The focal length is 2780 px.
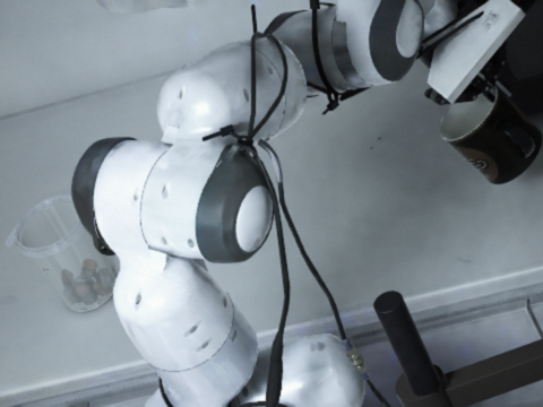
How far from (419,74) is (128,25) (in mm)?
442

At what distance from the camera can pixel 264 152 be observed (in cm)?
372.0

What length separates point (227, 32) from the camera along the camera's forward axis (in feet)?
12.732

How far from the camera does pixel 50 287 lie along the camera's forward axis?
3691 millimetres

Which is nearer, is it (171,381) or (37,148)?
(171,381)

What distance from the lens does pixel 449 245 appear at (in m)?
3.433

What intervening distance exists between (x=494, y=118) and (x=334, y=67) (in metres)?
0.288

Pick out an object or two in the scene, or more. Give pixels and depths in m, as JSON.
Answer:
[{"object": "black mug", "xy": [476, 124], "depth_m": 3.381}]

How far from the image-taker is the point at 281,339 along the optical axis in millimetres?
2854

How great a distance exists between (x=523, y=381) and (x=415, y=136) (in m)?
1.070

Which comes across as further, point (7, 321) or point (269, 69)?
point (7, 321)

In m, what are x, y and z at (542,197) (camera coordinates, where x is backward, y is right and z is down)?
(-3.430, 0.335, -0.008)

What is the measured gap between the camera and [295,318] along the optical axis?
11.315ft

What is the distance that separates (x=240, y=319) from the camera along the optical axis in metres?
2.893

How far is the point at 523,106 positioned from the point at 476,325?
29.6 centimetres

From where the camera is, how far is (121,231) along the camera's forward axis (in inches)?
110.60

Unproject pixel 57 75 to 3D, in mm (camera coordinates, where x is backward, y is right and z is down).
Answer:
(-3960, -306, -183)
